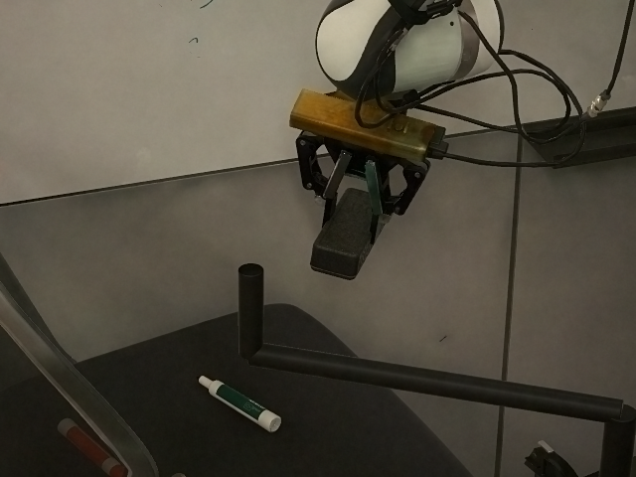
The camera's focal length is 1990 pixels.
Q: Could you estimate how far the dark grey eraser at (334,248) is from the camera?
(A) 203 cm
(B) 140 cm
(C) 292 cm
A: (A) 203 cm
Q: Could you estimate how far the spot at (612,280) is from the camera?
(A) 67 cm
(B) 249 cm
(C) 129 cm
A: (B) 249 cm
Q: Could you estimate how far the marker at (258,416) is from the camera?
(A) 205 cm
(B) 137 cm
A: (A) 205 cm
